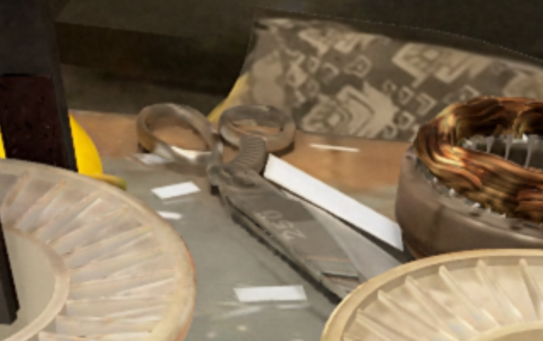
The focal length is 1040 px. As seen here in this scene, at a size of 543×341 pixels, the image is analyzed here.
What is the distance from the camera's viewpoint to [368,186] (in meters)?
0.588

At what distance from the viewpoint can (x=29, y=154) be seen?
29.9cm

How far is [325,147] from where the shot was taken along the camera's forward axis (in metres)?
0.634

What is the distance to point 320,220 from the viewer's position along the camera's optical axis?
515 mm

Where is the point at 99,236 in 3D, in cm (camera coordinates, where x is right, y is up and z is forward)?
(-4.5, -1.7, 27.2)

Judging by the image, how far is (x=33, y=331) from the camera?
0.226 meters

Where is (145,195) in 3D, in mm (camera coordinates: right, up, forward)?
(-66, -13, 546)

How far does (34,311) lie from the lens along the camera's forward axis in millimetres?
269

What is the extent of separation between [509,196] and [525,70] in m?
0.748

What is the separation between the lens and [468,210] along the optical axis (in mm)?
462

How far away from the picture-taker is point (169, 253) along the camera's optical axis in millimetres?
257
